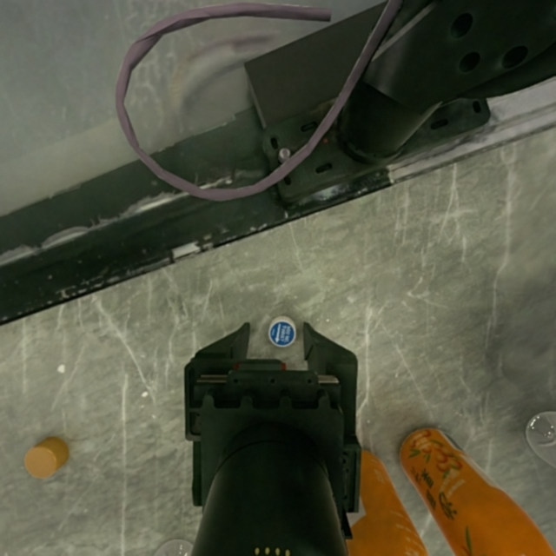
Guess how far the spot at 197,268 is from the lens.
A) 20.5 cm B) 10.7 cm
A) 20.5 cm
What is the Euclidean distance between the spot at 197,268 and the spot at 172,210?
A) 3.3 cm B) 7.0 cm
B) 7.0 cm
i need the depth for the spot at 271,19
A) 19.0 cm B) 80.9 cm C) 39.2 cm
A) 19.0 cm
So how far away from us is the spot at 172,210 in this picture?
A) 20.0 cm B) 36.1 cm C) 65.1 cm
A) 20.0 cm
